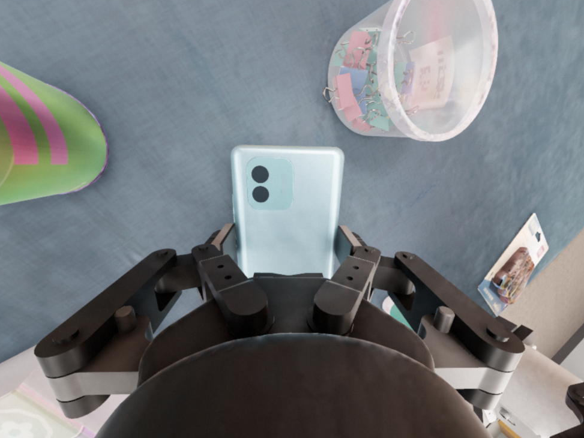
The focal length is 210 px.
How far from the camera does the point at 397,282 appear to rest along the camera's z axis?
0.108 m

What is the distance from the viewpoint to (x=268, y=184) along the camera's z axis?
0.444 feet

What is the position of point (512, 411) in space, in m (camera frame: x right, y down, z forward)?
(0.418, 0.366, 0.393)

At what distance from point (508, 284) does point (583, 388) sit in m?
0.245

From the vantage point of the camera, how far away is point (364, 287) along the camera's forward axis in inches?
2.95

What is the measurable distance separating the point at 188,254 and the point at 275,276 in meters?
0.054

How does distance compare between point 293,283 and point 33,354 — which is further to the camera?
point 33,354

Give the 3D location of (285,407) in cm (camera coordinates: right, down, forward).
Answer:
(-0.1, 2.0, 2.2)

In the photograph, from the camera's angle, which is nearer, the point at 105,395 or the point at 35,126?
the point at 105,395

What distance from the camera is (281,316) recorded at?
0.225ft

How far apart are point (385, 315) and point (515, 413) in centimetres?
60.3

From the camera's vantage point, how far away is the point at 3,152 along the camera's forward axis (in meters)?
0.074

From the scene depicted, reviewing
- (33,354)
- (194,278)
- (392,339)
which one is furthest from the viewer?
(33,354)

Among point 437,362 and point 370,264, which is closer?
point 437,362

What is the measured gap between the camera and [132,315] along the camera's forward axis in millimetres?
68

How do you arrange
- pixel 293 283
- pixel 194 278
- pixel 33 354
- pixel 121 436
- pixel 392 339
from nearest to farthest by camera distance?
pixel 121 436 < pixel 392 339 < pixel 293 283 < pixel 194 278 < pixel 33 354

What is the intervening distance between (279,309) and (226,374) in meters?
0.046

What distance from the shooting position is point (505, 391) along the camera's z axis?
1.334 feet

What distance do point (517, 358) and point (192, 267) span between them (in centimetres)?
12.3

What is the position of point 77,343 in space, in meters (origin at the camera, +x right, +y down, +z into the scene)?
(-0.058, 0.034, 0.056)

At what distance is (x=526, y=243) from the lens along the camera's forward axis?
37.6 centimetres

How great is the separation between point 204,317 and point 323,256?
0.102 metres

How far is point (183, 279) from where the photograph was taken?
105 millimetres
